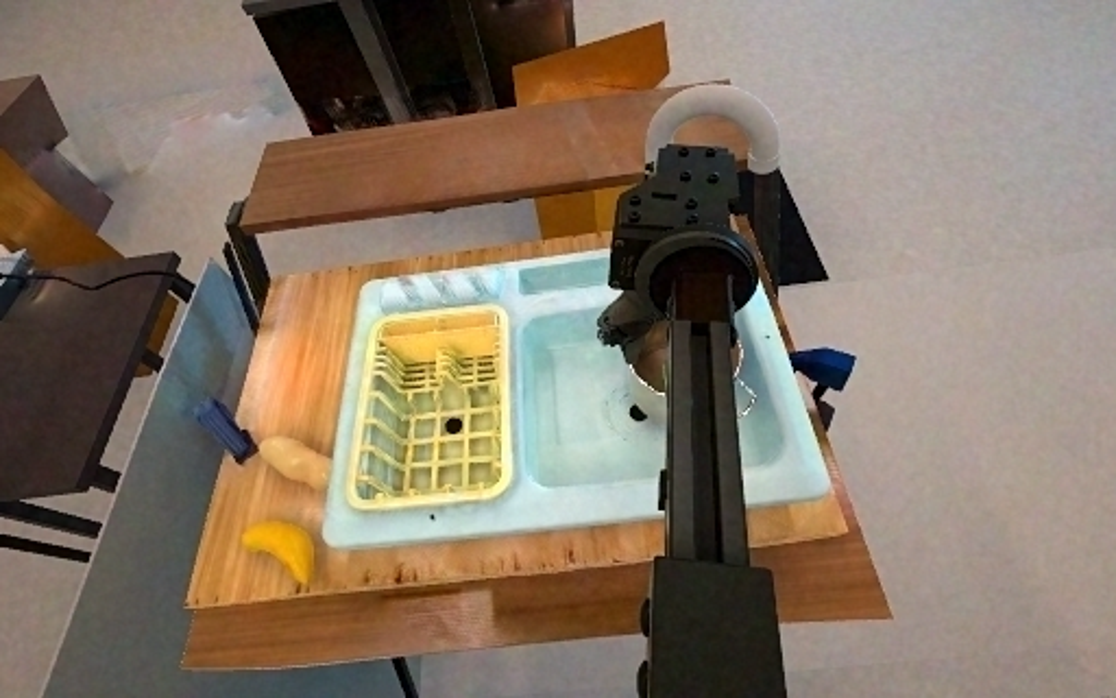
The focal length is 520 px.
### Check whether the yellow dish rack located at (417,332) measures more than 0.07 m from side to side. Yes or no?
yes

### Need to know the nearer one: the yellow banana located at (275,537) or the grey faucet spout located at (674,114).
grey faucet spout

